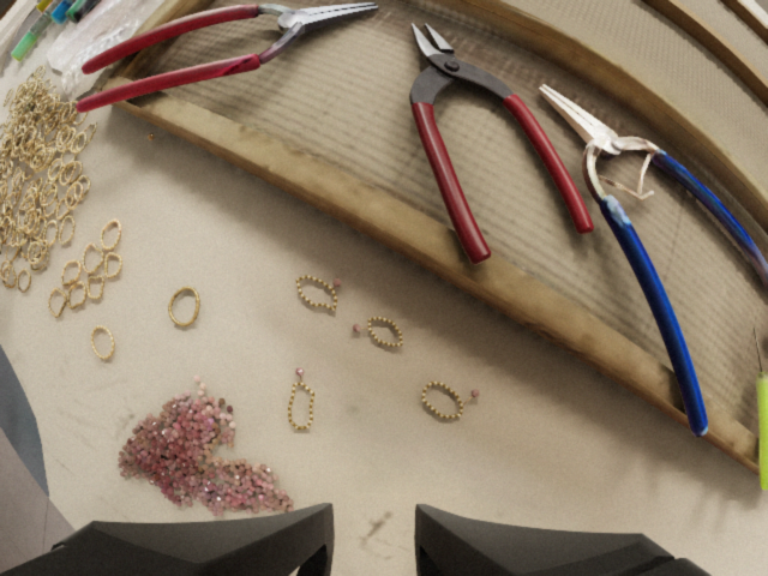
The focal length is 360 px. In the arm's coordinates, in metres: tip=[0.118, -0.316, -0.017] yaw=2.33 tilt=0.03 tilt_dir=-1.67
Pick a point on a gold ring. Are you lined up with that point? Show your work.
Gold ring: pixel (477, 393)
Where the gripper would land: (378, 474)
Gap right in the image ~ 0.038 m
Gap up in the image ~ 0.033 m
Image right, in the arm's axes = (cos(yaw), sin(yaw)) = (cos(2.33), sin(2.33)) = (-0.688, 0.725)
Image up, in the arm's axes = (-sin(yaw), cos(yaw)) = (-0.725, -0.688)
Move = gap right * image right + gap up * image up = 0.038 * (-0.688, 0.725) + 0.033 * (-0.725, -0.688) = (-0.050, 0.005) m
Target = tip + move = (0.118, -0.316) + (-0.050, 0.005) = (0.068, -0.311) m
Distance to move = sqrt((-0.050)**2 + 0.005**2) = 0.050 m
Lined up (within 0.02 m)? 0.050 >= 0.02, so no
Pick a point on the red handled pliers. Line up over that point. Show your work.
Red handled pliers: pixel (288, 21)
Where the gripper would land: (378, 474)
Gap right in the image ~ -0.042 m
Gap up in the image ~ 0.200 m
Image right, in the arm's axes = (cos(yaw), sin(yaw)) = (cos(2.33), sin(2.33)) = (-0.688, 0.725)
Image up, in the arm's axes = (-sin(yaw), cos(yaw)) = (-0.725, -0.688)
Move = gap right * image right + gap up * image up = -0.042 * (-0.688, 0.725) + 0.200 * (-0.725, -0.688) = (-0.116, -0.168) m
Target = tip + move = (0.118, -0.316) + (-0.116, -0.168) = (0.002, -0.484) m
Distance to move = sqrt((-0.116)**2 + (-0.168)**2) = 0.204 m
Lined up before the move (within 0.02 m)? 0.204 >= 0.02, so no
